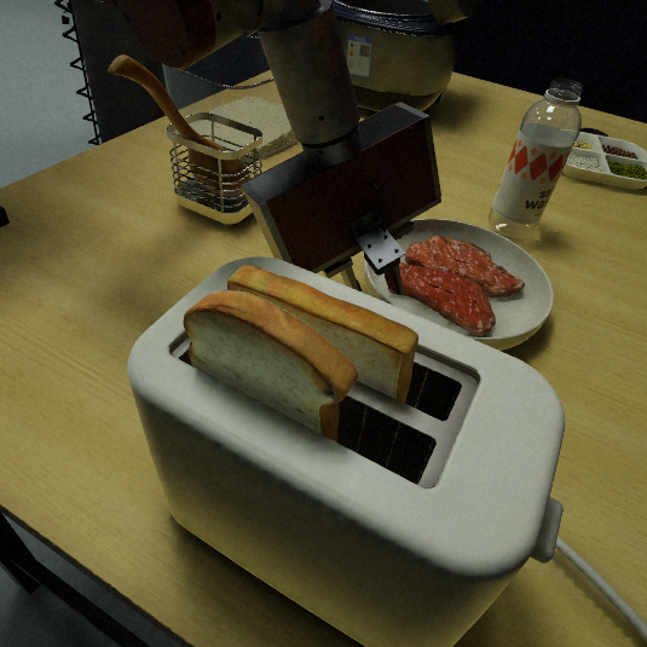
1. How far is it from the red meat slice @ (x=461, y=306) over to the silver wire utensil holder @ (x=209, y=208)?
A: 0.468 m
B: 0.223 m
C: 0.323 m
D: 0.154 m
C: 0.323 m
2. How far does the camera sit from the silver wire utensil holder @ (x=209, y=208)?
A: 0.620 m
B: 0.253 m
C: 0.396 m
A: 0.620 m
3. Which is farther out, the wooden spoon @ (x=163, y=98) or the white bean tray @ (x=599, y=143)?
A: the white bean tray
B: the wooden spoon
A: the white bean tray
